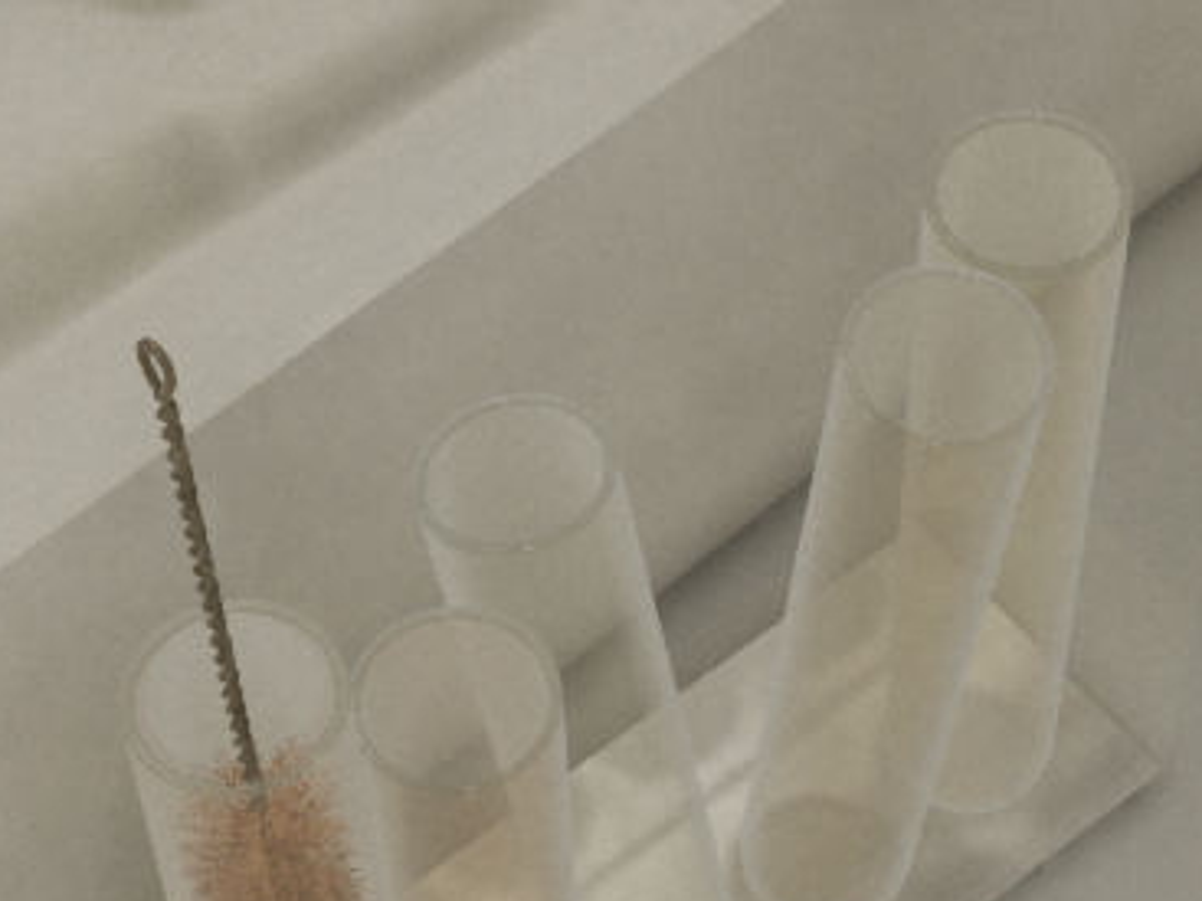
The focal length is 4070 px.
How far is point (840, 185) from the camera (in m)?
0.705
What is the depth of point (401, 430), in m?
0.647
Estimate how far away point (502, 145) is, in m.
0.627
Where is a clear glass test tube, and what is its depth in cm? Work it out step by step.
Location: (931, 440)
Endpoints: (803, 524), (998, 563)
Apparent span = sqrt((998 - 803)**2 + (563 - 524)**2) = 199 px
True span ~ 3.0 cm
Distance from the camera = focal length * true span / apparent span = 4070 * 3.0 / 199 = 61.4 cm
